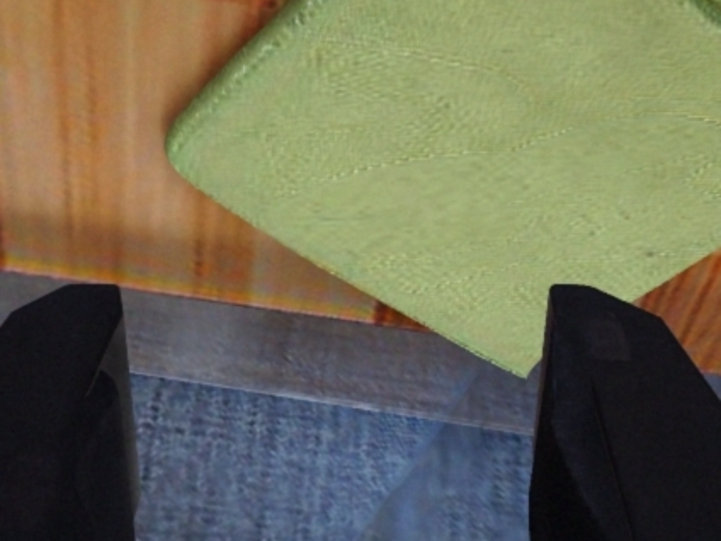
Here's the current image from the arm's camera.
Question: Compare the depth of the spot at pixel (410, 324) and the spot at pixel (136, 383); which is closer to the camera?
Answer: The spot at pixel (410, 324).

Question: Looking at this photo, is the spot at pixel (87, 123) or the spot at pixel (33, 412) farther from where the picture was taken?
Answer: The spot at pixel (87, 123).

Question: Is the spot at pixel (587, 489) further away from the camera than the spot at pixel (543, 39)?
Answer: No.

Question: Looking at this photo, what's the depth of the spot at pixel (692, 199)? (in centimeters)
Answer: 26.7 cm.

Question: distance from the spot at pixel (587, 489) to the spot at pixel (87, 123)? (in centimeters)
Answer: 19.3 cm.

